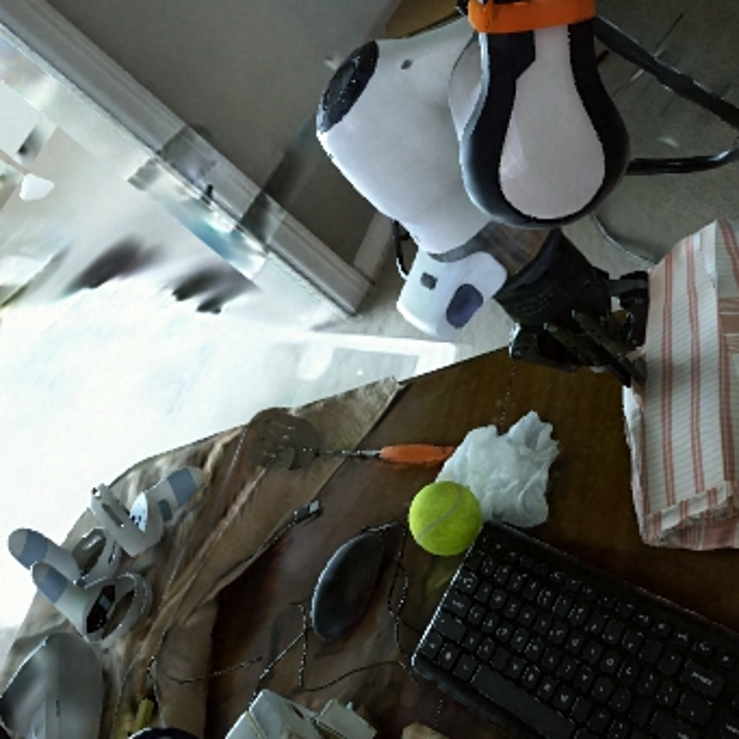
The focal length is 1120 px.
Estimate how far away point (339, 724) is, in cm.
76.2
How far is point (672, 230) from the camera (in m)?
2.380
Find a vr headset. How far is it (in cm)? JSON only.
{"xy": [48, 698], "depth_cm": 120.0}
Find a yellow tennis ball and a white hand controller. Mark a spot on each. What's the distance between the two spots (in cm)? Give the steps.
Yellow tennis ball: at (447, 503), depth ≈ 97.0 cm
White hand controller: at (94, 601), depth ≈ 128.8 cm
Difference in the image plane ≈ 43.7 cm
Depth difference = 128.8 - 97.0 = 31.8 cm
Total distance = √(difference in the image plane² + depth difference²) = √(43.7² + 31.8²) = 54.0 cm
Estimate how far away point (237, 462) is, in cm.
132.8
